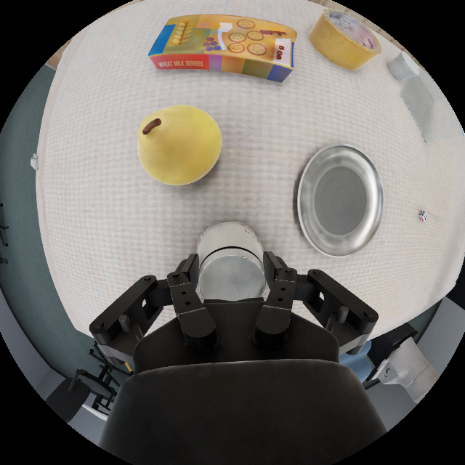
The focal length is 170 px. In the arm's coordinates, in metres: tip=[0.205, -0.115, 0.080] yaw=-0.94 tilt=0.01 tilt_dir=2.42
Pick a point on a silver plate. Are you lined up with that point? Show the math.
Silver plate: at (336, 206)
Where the gripper would land: (230, 247)
Offset right in the picture ≈ 0.127 m
Offset up in the picture ≈ 0.046 m
Picture right, in the arm's axes = (cos(yaw), sin(yaw)) = (cos(-0.94), sin(-0.94)) = (0.590, -0.808)
Picture up, in the arm's axes = (-sin(yaw), cos(yaw)) = (0.808, 0.590)
Move = offset right × picture right + offset up × picture up = 0.127 × (0.590, -0.808) + 0.046 × (0.808, 0.590) = (0.112, -0.075) m
New position = tip + move = (0.205, -0.115) + (0.112, -0.075) = (0.317, -0.190) m
Length of the move = √(0.112² + (-0.075)²) = 0.135 m
Lined up (within 0.02 m)? 0.135 ≥ 0.02, so no
